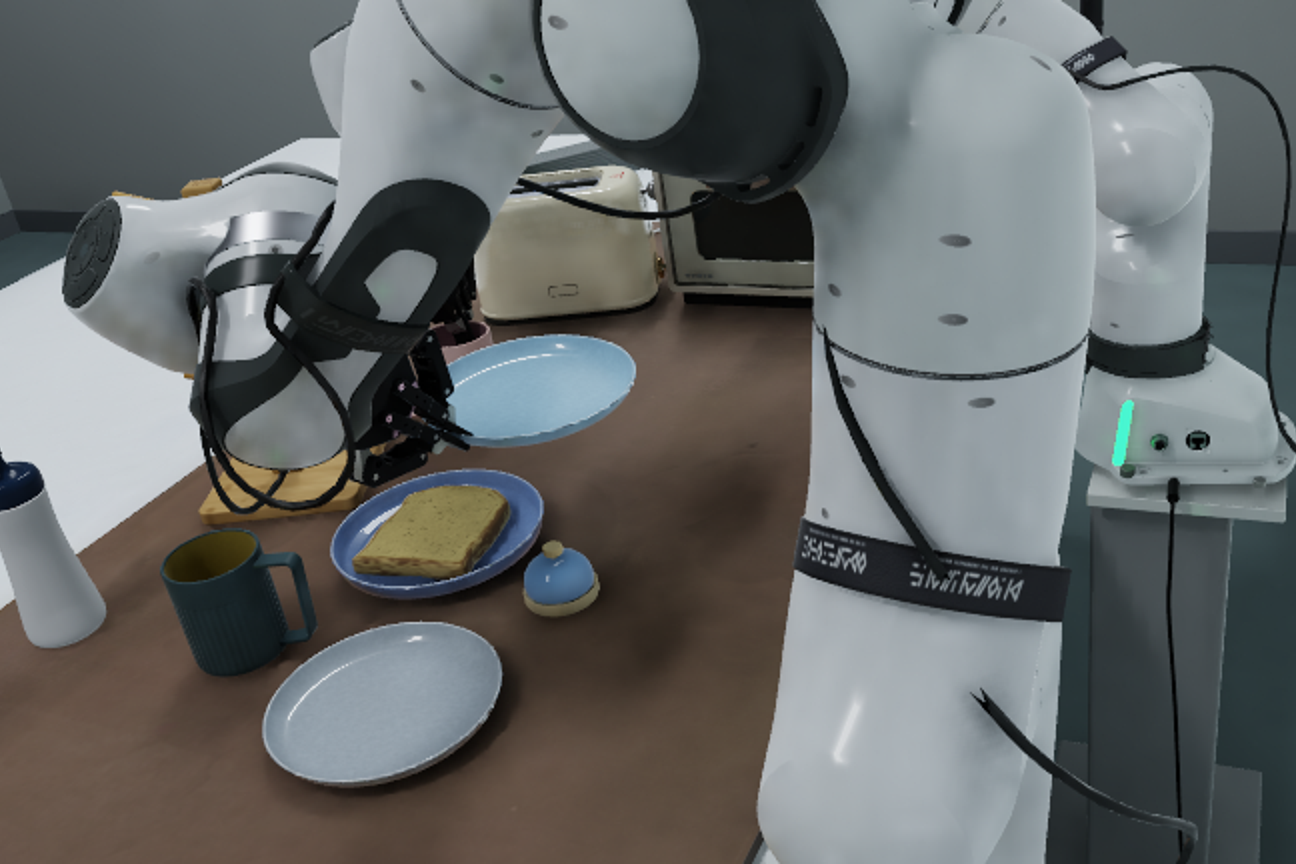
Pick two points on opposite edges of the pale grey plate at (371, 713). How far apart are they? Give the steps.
Actual size ≈ 18.6 cm
Edge pixels: (268, 750), (499, 658)
Size in pixels = sqrt((499 - 268)^2 + (750 - 658)^2) = 249 px
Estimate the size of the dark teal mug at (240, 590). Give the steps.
Actual size ≈ 12.1 cm
Edge pixels: (216, 530), (269, 661)
Size in pixels = sqrt((269 - 216)^2 + (661 - 530)^2) = 141 px
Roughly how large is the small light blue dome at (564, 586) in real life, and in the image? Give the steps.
Actual size ≈ 6.3 cm
Edge pixels: (527, 568), (593, 601)
Size in pixels = sqrt((593 - 527)^2 + (601 - 568)^2) = 74 px
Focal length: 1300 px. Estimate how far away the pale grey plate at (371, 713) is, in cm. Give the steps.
Depth = focal length * actual size / size in pixels = 1300 * 18.6 / 249 = 97.1 cm
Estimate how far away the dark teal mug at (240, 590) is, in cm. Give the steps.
Depth = focal length * actual size / size in pixels = 1300 * 12.1 / 141 = 111.6 cm
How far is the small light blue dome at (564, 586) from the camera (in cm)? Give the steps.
Depth = focal length * actual size / size in pixels = 1300 * 6.3 / 74 = 110.7 cm
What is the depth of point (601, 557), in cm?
117.2
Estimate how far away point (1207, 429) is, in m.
1.319
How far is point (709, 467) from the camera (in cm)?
128.6
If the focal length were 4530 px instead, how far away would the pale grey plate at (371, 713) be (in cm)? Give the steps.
Depth = focal length * actual size / size in pixels = 4530 * 18.6 / 249 = 338.4 cm
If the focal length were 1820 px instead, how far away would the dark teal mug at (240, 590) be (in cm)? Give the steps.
Depth = focal length * actual size / size in pixels = 1820 * 12.1 / 141 = 156.2 cm
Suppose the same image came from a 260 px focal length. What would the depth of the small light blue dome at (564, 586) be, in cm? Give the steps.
Depth = focal length * actual size / size in pixels = 260 * 6.3 / 74 = 22.1 cm
